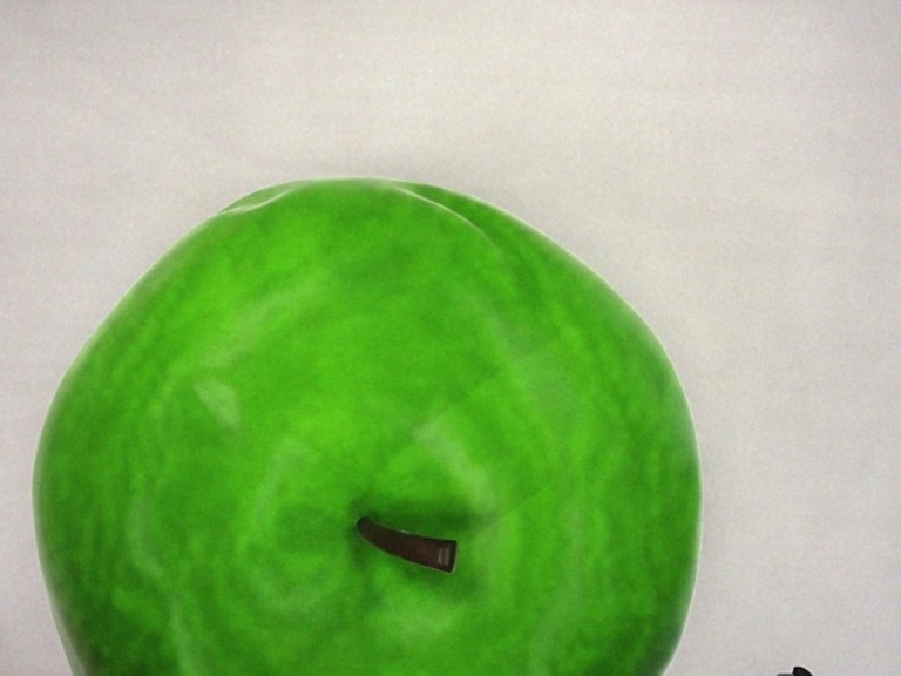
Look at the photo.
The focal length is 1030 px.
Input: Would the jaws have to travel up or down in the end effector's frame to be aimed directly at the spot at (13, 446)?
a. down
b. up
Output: a. down
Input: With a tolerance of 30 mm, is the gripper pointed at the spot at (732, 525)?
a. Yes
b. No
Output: b. No
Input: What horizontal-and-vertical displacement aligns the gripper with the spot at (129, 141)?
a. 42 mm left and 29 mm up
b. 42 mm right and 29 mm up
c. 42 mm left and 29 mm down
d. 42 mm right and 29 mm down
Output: a. 42 mm left and 29 mm up
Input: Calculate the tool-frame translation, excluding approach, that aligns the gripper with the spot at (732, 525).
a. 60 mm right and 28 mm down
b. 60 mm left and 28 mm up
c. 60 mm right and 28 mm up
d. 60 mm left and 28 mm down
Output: a. 60 mm right and 28 mm down
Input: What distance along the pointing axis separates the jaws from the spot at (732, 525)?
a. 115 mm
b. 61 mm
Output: b. 61 mm
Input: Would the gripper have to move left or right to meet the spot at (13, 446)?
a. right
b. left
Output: b. left
